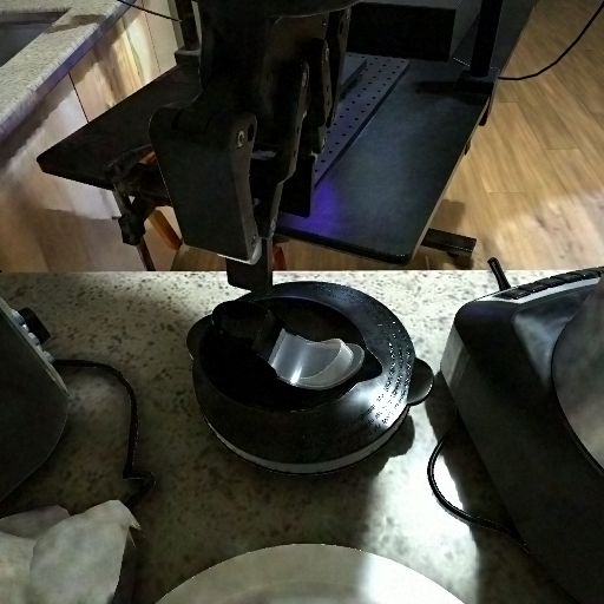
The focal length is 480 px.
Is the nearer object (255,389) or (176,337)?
(255,389)

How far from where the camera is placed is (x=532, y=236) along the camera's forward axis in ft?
5.548

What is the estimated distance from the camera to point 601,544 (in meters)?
0.215

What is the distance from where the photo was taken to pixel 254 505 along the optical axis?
0.985 feet

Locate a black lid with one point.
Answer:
(334, 345)

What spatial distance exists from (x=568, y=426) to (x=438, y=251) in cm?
150.4

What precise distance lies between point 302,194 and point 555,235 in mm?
1683

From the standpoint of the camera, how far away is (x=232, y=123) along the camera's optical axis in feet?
0.465

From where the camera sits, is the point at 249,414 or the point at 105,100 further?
the point at 105,100

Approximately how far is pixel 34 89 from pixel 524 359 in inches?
33.34

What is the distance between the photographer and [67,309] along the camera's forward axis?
42.5cm

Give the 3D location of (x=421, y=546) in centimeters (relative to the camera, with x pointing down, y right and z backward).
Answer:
(14.1, 6.9, -27.9)

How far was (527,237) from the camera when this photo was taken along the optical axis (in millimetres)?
1688

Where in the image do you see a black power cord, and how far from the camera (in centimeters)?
[136,473], 31.1 centimeters

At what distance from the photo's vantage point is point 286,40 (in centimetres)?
16.8

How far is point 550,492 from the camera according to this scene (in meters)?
0.235

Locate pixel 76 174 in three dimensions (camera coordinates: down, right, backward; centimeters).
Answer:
(-19.0, -33.5, -71.6)

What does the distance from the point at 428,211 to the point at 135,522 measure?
0.473m

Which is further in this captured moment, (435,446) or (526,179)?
(526,179)
